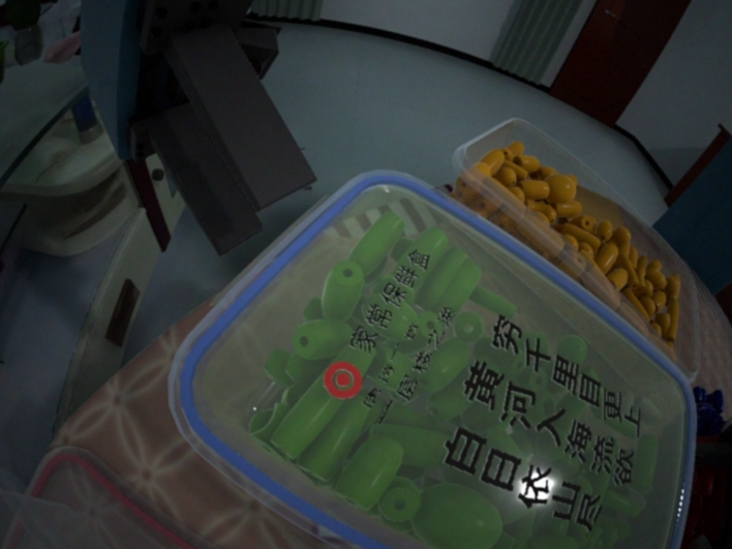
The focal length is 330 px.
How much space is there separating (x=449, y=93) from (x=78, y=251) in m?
1.90

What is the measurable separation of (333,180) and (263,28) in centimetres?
93.6

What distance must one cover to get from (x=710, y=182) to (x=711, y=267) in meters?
0.14

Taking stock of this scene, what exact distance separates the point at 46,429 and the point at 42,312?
205mm

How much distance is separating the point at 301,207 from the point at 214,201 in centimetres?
84.0

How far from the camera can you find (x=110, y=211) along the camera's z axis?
463mm

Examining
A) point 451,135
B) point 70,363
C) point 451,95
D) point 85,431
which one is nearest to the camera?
point 85,431

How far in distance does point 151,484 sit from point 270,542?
0.193ft

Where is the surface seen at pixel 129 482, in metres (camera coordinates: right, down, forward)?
(-0.107, 0.094, 0.103)

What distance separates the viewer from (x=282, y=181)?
9.6 cm

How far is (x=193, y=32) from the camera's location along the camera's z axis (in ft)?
0.26

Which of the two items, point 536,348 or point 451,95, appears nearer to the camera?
point 536,348

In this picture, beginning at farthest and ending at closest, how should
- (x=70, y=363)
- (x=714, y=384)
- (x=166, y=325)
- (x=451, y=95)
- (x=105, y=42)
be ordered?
1. (x=451, y=95)
2. (x=166, y=325)
3. (x=70, y=363)
4. (x=714, y=384)
5. (x=105, y=42)

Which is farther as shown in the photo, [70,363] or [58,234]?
[58,234]

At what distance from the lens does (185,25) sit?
2.94 inches

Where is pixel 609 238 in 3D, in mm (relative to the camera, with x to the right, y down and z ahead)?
(212, -32, 235)

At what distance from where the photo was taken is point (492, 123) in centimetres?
159.9

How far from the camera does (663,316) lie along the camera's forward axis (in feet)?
0.60

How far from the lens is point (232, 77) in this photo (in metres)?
0.09

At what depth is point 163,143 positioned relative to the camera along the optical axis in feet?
0.40

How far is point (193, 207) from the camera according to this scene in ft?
0.42

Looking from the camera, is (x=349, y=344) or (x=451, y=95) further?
(x=451, y=95)

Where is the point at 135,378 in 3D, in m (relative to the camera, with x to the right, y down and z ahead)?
(-0.112, 0.051, 0.130)
